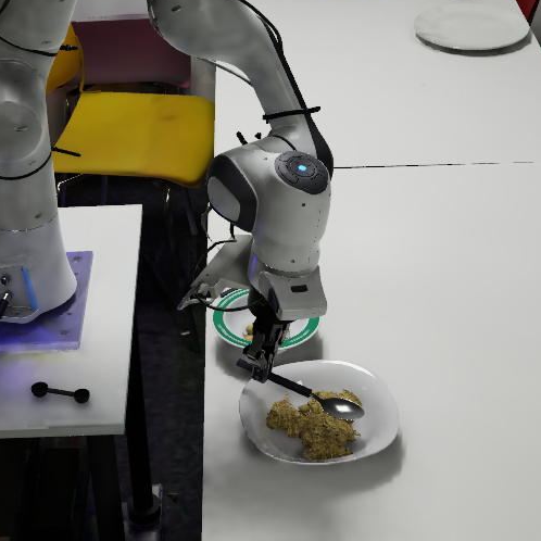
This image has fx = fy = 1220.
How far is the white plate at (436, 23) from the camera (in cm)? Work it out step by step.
Actual span ≈ 26.1 cm
Edge pixels: (413, 26), (528, 26)
Apparent span = 528 - 413 = 115 px
Distance = focal length * actual span / apparent span = 1220 * 26.1 / 115 = 276.9 cm
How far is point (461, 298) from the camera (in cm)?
193.7
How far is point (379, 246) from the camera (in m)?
2.077
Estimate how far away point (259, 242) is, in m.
1.537
